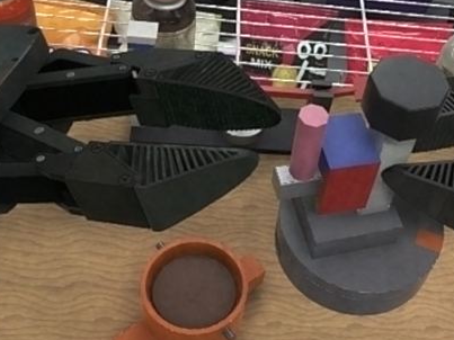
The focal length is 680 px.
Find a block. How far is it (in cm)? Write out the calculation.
Pixel: (338, 155)
Opposite edges: (341, 211), (358, 112)
Apparent size = sqrt((358 - 341)**2 + (211 - 112)**2) = 100 px
True size ~ 4.7 cm
Depth = focal length * true size / apparent size = 680 * 4.7 / 100 = 32.0 cm
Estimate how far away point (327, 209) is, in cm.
31.9
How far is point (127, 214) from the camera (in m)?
0.28
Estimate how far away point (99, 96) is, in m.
0.33
